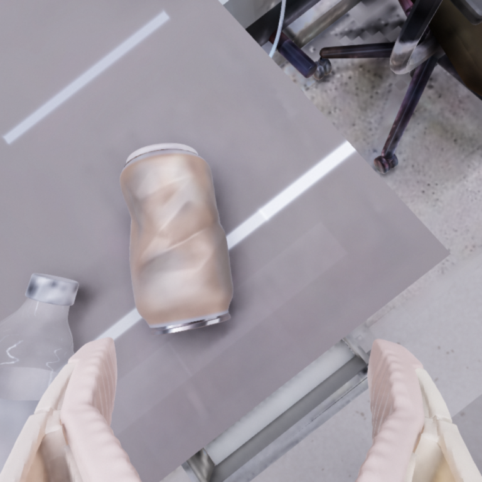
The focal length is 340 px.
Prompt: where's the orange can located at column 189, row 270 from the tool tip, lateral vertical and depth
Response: left: 31 millimeters; up: 14 millimeters; forward: 53 millimeters

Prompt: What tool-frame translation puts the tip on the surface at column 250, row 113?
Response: right: 7 millimeters; up: 105 millimeters; forward: 168 millimeters

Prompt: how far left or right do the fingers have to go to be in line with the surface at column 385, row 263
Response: right: 107 millimeters

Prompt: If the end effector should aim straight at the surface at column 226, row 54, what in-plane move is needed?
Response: left: 14 millimeters; up: 153 millimeters

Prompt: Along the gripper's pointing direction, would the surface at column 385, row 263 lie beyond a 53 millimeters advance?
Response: yep

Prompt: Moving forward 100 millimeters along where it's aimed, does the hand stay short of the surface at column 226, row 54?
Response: yep

